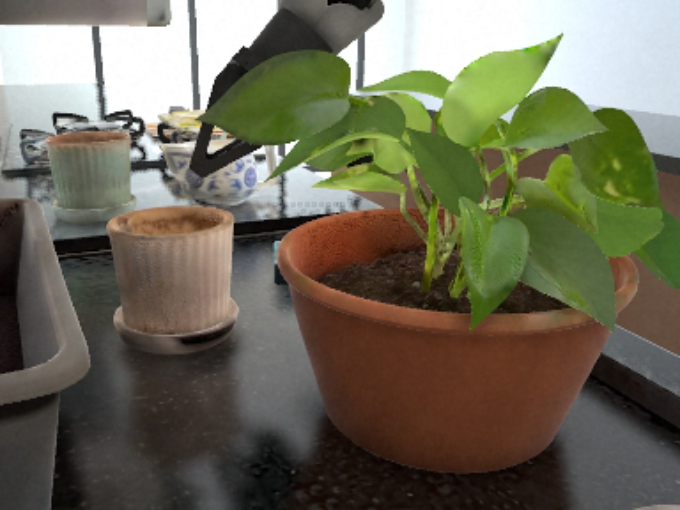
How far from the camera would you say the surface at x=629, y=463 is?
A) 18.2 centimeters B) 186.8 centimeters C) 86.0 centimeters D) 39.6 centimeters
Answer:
D
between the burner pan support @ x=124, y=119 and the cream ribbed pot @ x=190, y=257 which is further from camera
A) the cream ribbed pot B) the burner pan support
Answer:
B
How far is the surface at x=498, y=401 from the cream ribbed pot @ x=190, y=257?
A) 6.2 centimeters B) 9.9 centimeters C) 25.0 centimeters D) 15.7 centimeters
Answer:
C
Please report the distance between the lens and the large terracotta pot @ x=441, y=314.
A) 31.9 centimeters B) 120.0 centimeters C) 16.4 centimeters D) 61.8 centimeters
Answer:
A
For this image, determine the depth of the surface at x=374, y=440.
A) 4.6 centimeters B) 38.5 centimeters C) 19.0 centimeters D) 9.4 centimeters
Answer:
B
